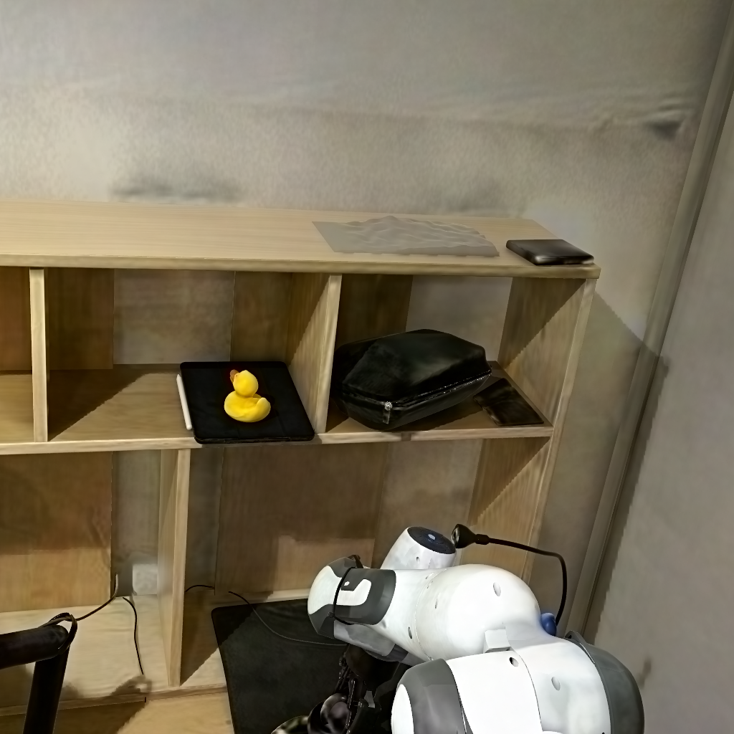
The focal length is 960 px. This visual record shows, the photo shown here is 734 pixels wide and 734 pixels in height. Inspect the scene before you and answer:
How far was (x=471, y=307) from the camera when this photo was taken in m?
1.747

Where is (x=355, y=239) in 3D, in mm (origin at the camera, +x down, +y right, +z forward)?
(-188, -16, 1419)

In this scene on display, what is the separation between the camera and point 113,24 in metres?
1.385

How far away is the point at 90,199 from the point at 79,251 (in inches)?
10.83

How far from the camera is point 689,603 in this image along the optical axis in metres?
1.810

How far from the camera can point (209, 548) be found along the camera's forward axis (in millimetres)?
1825

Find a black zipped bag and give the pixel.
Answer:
[431, 367]

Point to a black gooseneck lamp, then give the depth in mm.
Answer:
(463, 536), 1280 mm

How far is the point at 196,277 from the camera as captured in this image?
62.34 inches

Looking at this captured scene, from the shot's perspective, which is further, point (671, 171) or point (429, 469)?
point (429, 469)

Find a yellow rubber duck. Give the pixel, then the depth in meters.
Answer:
[253, 403], 1.418 meters

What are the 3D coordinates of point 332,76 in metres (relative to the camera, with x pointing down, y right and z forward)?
(-0.453, -0.053, 1.500)

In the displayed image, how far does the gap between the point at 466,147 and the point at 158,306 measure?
1.892ft

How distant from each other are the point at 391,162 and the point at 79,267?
578 millimetres

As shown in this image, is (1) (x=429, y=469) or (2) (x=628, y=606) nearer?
(1) (x=429, y=469)

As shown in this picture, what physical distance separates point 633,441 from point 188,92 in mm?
1129

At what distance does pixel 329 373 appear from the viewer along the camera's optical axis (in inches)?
55.26

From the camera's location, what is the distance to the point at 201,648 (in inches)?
65.64

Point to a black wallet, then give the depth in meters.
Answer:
(557,251), 1.443 meters

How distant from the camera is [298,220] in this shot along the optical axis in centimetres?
148.3

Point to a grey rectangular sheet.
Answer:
[403,231]

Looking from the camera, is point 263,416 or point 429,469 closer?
point 263,416
